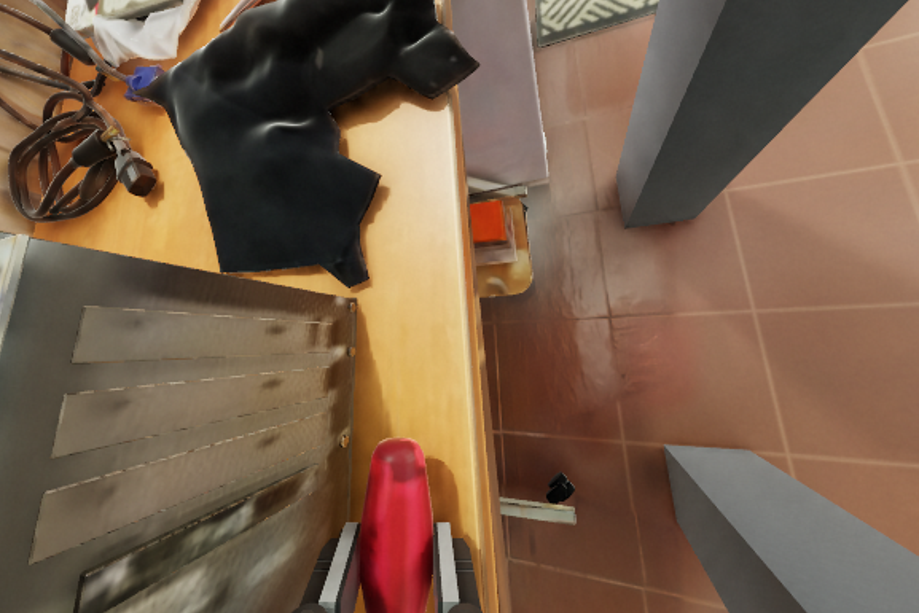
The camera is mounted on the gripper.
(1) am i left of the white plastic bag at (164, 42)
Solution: no
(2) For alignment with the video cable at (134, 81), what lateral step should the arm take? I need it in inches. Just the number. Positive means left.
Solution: +10.0
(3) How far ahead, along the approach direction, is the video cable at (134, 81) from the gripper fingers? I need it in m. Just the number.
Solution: 0.170
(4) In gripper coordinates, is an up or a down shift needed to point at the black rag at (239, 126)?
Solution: up
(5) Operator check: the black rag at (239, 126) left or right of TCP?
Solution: left
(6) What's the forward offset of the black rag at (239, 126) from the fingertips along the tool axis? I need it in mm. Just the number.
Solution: 76
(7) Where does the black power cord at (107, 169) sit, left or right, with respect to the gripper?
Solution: left
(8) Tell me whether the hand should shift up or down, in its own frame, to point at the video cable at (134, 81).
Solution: up
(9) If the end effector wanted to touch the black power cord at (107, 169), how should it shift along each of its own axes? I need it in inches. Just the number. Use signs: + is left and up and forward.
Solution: +11.1, +8.3, +7.0
